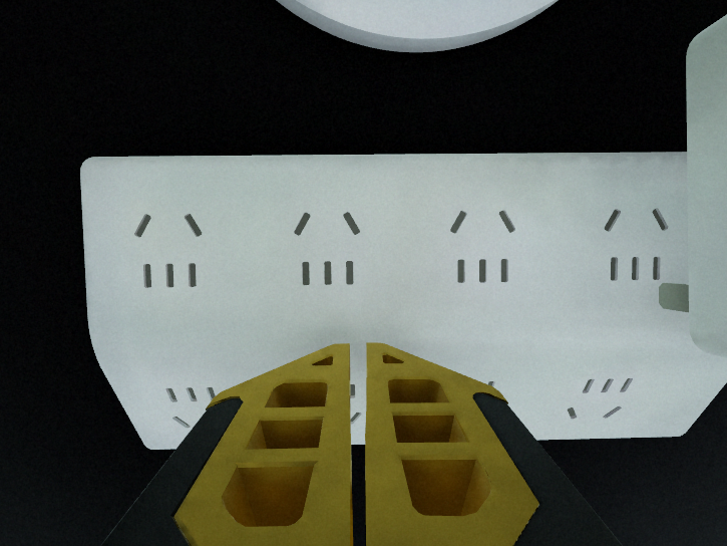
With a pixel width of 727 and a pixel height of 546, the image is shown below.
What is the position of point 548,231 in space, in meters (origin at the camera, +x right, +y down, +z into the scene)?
(0.054, -0.012, 0.105)

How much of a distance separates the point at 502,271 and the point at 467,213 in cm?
2.0

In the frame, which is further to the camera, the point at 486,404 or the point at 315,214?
the point at 315,214

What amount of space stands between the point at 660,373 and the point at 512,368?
0.049 metres

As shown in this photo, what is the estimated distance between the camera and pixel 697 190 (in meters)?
0.070

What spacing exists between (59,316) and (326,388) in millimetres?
135

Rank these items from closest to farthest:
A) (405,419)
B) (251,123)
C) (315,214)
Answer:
(405,419) < (315,214) < (251,123)

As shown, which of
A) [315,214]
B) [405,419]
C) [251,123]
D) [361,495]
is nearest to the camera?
[405,419]

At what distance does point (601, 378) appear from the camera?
0.117 metres

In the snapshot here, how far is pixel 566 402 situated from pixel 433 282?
2.63 inches

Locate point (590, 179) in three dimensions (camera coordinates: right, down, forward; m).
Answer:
(0.066, -0.027, 0.104)

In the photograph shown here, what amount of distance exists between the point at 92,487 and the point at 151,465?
33 mm

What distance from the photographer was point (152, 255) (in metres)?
0.102

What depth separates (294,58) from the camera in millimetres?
117

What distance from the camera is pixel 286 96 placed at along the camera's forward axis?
12.1 centimetres

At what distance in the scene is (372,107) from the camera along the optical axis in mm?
123

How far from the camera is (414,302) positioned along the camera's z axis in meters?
0.105

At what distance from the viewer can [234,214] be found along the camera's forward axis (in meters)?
0.102

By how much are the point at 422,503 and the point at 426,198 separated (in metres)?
0.075

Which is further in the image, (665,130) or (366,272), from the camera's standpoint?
(665,130)

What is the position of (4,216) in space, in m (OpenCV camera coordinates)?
(-0.132, -0.021, 0.131)

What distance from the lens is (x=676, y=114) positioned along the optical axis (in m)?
0.127

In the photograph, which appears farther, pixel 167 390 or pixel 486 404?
pixel 167 390
